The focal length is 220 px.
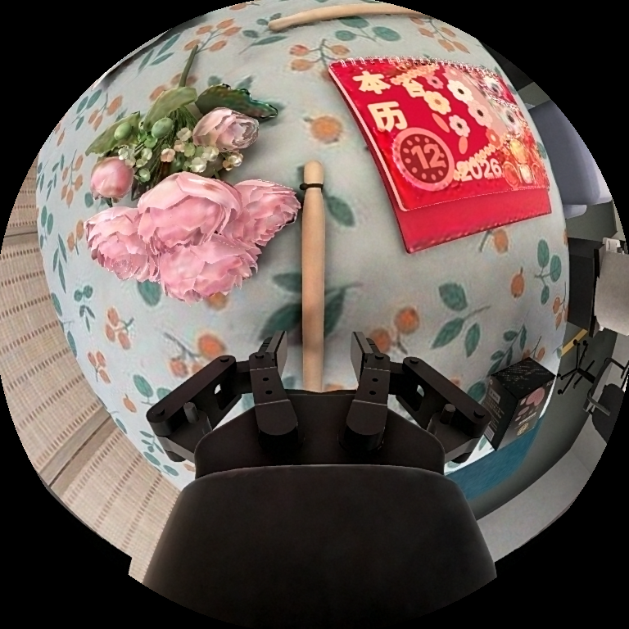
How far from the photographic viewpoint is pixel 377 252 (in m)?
0.15

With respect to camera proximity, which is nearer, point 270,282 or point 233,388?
point 233,388

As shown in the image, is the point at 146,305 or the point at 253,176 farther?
the point at 146,305

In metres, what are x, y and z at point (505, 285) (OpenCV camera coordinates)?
(0.186, -0.028, 0.156)

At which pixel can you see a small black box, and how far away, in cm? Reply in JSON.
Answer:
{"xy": [524, 384], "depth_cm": 14.8}

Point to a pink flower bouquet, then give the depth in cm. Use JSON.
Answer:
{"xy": [128, 245], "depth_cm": 8.4}

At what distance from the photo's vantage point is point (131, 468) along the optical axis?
0.910 feet

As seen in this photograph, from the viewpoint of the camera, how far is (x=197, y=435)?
6.6 cm

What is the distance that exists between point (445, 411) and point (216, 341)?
0.17 metres

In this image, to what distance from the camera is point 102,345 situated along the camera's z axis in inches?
7.06

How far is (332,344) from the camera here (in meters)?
0.17

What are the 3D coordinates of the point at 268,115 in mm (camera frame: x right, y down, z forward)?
(-32, -137, 106)

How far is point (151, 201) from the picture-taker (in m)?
0.06

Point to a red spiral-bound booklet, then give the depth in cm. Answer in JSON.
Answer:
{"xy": [486, 148], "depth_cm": 10.8}

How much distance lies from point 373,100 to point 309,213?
0.355 ft

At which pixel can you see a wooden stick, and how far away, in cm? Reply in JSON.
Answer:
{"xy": [314, 261], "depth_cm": 13.9}

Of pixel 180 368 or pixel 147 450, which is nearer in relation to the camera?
pixel 180 368

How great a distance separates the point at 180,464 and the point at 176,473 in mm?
48

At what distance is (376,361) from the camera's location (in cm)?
10.9

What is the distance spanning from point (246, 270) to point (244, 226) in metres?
0.03

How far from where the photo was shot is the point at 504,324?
0.553 ft
